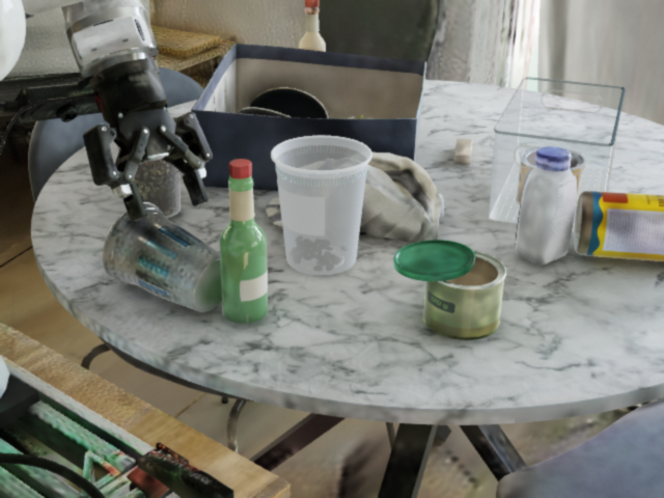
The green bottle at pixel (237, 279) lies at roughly 94.0 centimeters from the camera.
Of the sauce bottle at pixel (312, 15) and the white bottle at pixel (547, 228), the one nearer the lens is the white bottle.
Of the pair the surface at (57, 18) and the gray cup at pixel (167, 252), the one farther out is the surface at (57, 18).
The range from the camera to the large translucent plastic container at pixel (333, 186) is 99.9 centimeters.
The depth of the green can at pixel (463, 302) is 92.3 centimeters.
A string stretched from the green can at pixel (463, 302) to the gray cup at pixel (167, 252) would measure 31.6 centimeters.
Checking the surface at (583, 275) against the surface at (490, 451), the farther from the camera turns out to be the surface at (490, 451).
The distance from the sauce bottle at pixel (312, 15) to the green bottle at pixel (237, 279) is 79.1 centimeters.
